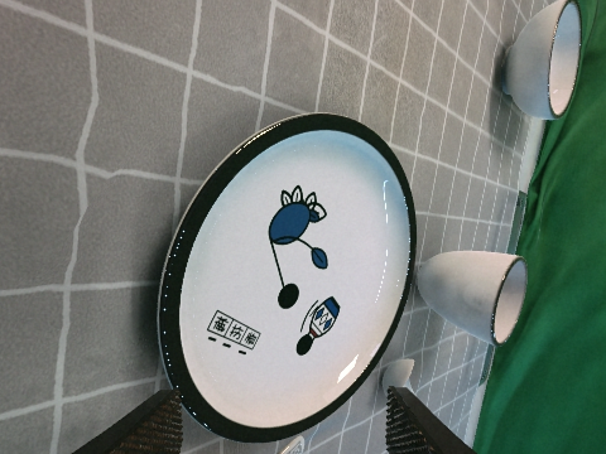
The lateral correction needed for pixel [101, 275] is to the left.
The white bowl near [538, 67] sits 0.304 meters from the camera.
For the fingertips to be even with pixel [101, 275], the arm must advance 0.035 meters.
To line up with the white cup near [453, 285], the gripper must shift right.
